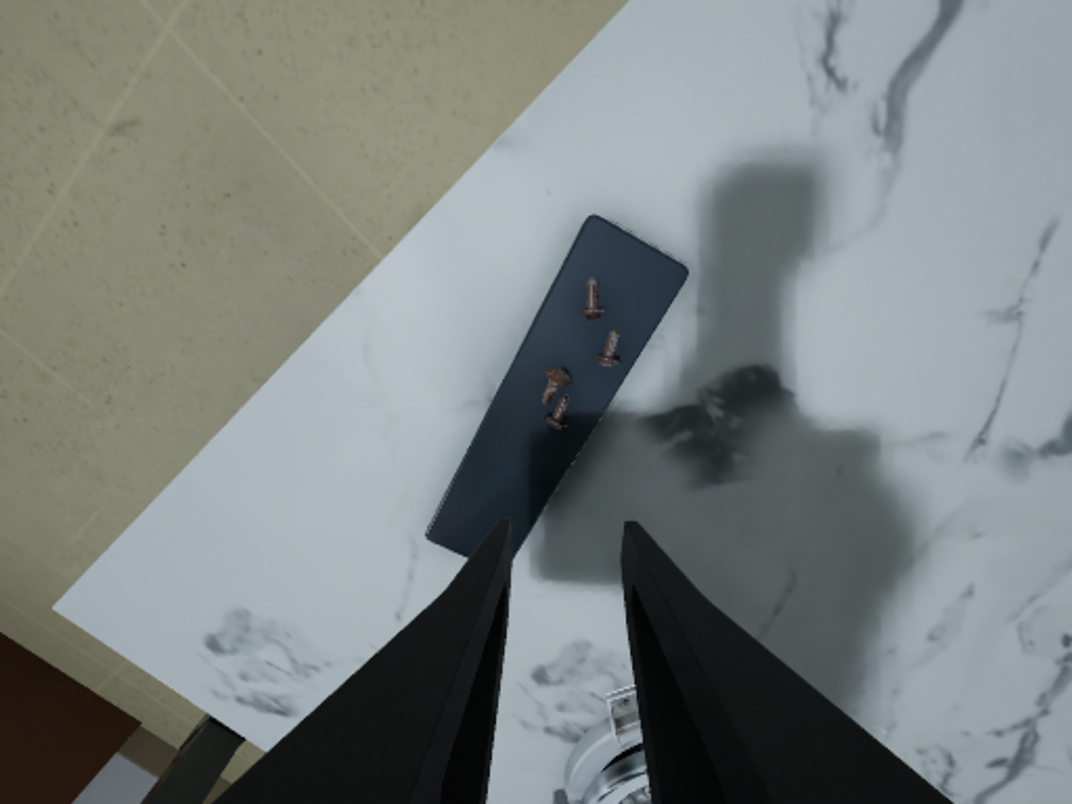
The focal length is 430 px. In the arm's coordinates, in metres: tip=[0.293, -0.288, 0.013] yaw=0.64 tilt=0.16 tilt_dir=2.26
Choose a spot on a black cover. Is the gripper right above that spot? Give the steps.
Black cover: at (641, 287)
Where the gripper would land: (565, 475)
Offset right in the picture ≈ 0.021 m
Offset up in the picture ≈ 0.059 m
Picture right, in the arm's axes = (cos(yaw), sin(yaw)) = (cos(0.64), sin(0.64)) = (0.802, 0.597)
Picture up, in the arm's axes = (-sin(yaw), cos(yaw)) = (-0.597, 0.802)
Move = offset right × picture right + offset up × picture up = 0.021 × (0.802, 0.597) + 0.059 × (-0.597, 0.802) = (-0.018, 0.060) m
Target = tip + move = (0.293, -0.288) + (-0.018, 0.060) = (0.275, -0.228) m
Distance to move = √((-0.018)² + 0.060²) = 0.063 m
Lined up (within 0.02 m)? 0.063 ≥ 0.02, so no
